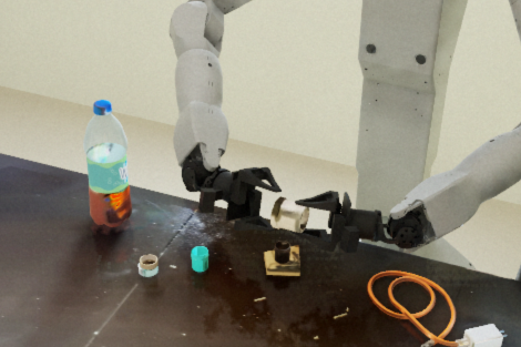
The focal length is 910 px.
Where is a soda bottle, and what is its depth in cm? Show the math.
Position in the image: (113, 189)
Edges: (87, 171), (127, 169)
Apparent size = sqrt((127 - 87)^2 + (171 - 169)^2) = 40 px
Real size: about 7.9 cm
Depth = focal length * real size / apparent size = 910 * 7.9 / 40 = 179.7 cm
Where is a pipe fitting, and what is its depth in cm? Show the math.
Position in the image: (296, 218)
Edges: (285, 229), (294, 202)
Apparent size = sqrt((294 - 285)^2 + (229 - 202)^2) = 28 px
Real size: about 5.5 cm
Depth = focal length * real size / apparent size = 910 * 5.5 / 28 = 178.8 cm
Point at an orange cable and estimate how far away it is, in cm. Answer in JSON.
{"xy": [466, 343], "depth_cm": 169.9}
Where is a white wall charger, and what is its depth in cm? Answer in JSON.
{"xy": [494, 338], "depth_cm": 170.2}
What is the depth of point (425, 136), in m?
2.271
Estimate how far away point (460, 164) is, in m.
1.843
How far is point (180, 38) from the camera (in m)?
2.047
